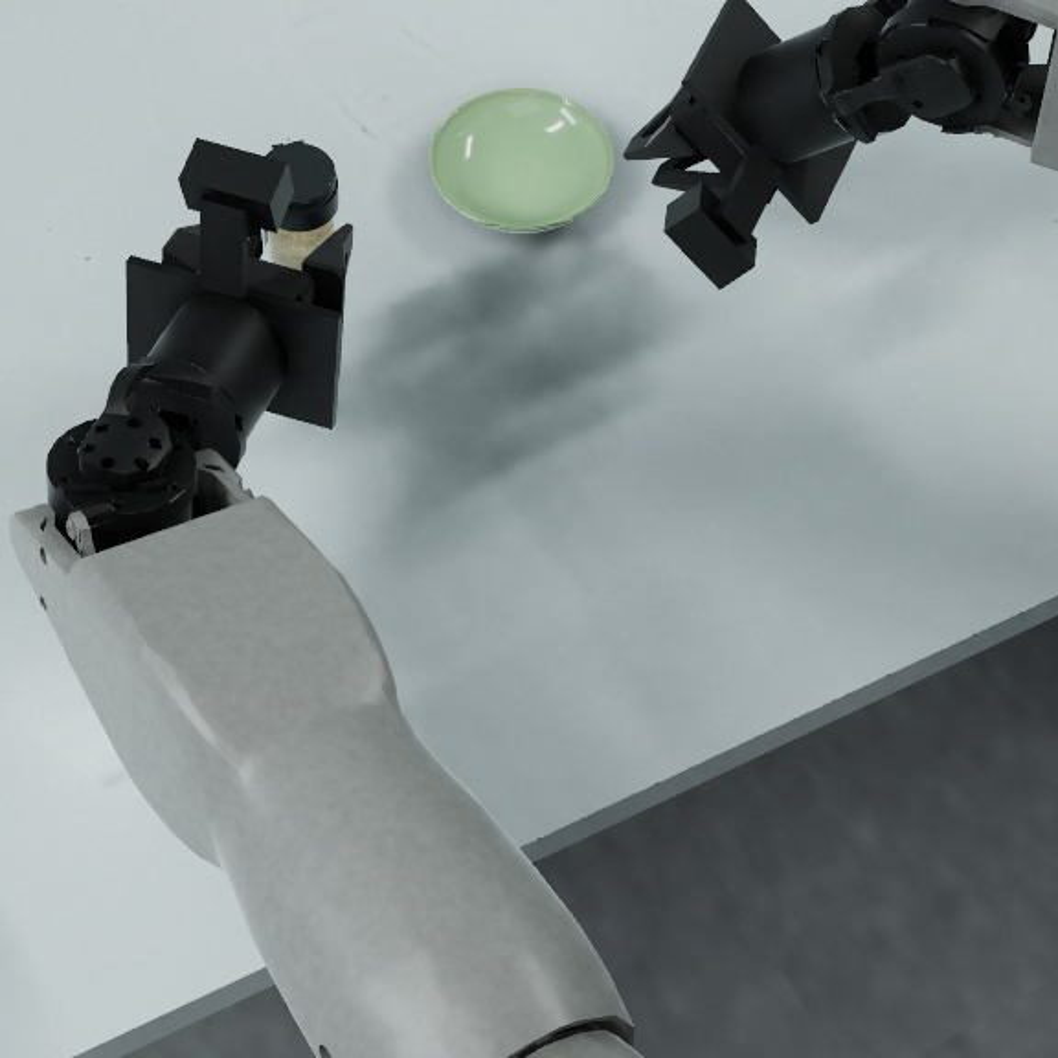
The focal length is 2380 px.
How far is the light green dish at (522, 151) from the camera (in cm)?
129.3
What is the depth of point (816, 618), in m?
1.174
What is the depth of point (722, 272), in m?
1.142
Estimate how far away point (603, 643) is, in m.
1.162
